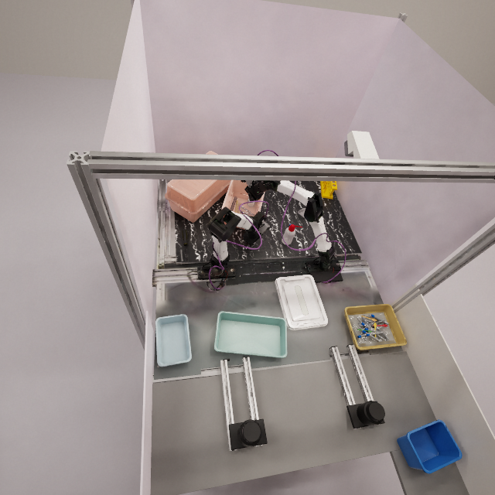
Q: real length of the blue tub at (435,442)? Answer in feet.
A: 0.7ft.
Q: Say which is physically larger, the teal tub at (246,336) or the light blue tub at (171,331).
A: The teal tub.
Q: Tell me if the teal tub at (246,336) is wider than 1.2ft.
A: No.
Q: How wide is the light blue tub at (171,331)? Answer in feet.
A: 0.5ft.
